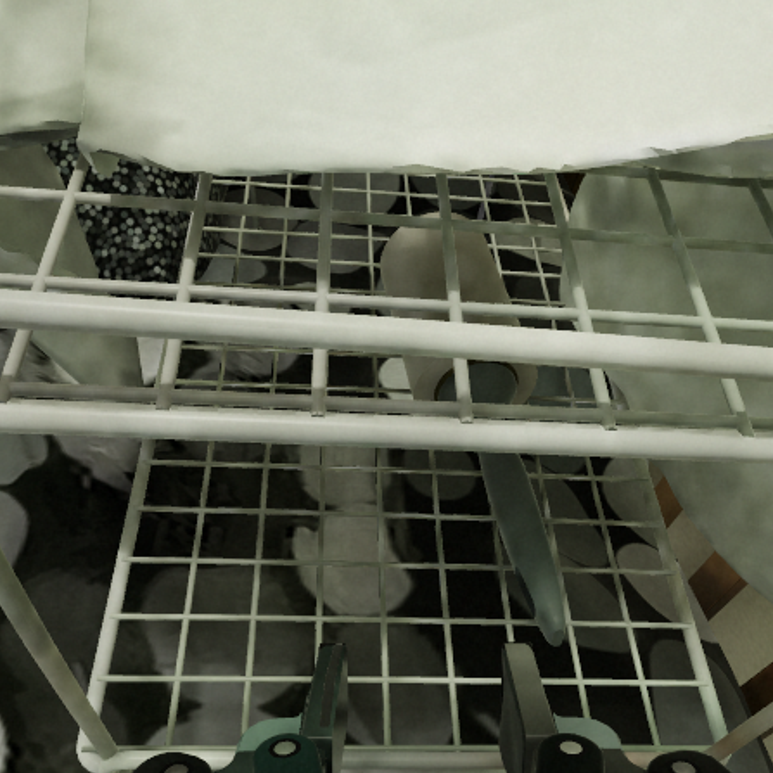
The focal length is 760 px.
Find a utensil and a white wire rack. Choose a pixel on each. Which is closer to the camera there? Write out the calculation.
Utensil: pixel (533, 536), depth ≈ 30.1 cm
White wire rack: pixel (436, 754), depth ≈ 26.7 cm
Comparison: 26.7 < 30.1
Closer to the camera: white wire rack
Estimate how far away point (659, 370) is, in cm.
12.7
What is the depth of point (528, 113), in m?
0.137
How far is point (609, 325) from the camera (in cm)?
39.9
